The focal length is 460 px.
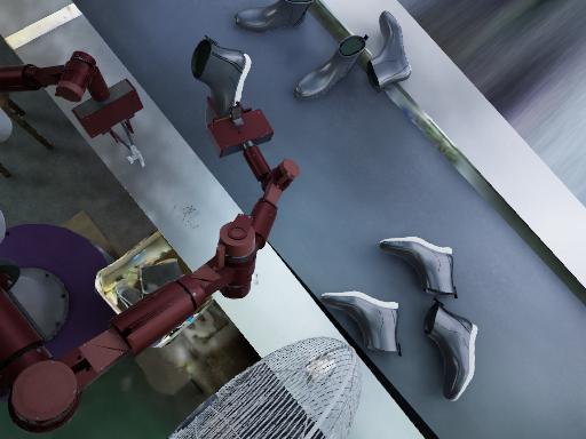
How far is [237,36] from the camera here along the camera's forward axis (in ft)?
5.16

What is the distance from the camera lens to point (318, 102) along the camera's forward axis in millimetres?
1555

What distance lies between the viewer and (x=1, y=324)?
0.69 m

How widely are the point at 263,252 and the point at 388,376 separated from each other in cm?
52.1

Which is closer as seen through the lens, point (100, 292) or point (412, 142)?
point (100, 292)

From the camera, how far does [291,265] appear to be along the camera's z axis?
1.40 metres

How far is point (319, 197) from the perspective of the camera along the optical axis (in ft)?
4.83

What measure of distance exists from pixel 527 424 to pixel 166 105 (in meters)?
1.48

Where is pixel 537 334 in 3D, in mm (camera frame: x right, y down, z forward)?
(773, 364, 1462)

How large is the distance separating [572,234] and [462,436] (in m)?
0.74

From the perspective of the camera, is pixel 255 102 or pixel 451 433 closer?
pixel 451 433

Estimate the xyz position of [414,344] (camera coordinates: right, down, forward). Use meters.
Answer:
(0.369, 0.379, 1.398)

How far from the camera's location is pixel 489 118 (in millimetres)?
1585

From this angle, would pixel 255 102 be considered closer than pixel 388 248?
No

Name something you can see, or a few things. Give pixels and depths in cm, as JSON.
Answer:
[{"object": "dark grey boot", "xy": [227, 80], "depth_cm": 122.2}]

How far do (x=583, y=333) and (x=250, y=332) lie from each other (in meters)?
1.07

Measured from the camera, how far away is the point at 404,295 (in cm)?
143.2

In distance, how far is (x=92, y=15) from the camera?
1.51 meters
